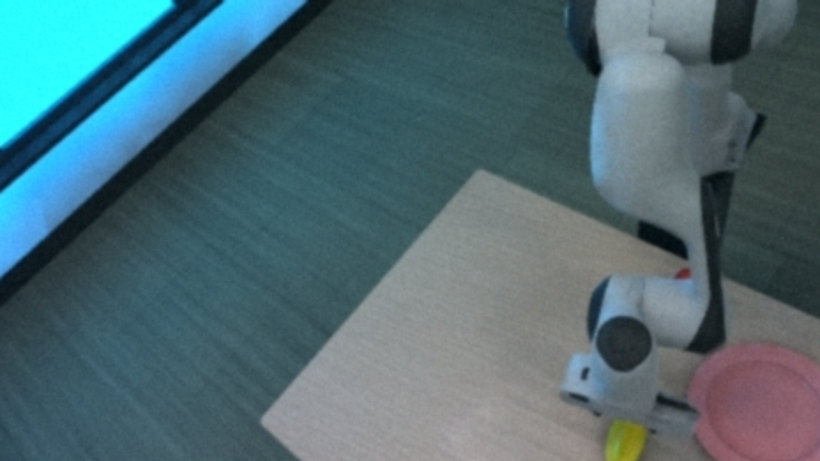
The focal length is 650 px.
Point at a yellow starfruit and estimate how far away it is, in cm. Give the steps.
Location: (617, 445)
Edges: (606, 444), (641, 451)
Span in the image = √((641 − 606)² + (451 − 444)²) = 36 px
True span ≈ 5.8 cm
Distance = focal length × true span / span in the image = 650 × 5.8 / 36 = 104.7 cm
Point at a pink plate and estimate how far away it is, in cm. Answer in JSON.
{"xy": [767, 401], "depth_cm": 110.9}
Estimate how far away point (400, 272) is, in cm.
147.1
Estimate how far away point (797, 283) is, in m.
1.912
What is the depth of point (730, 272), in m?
1.986
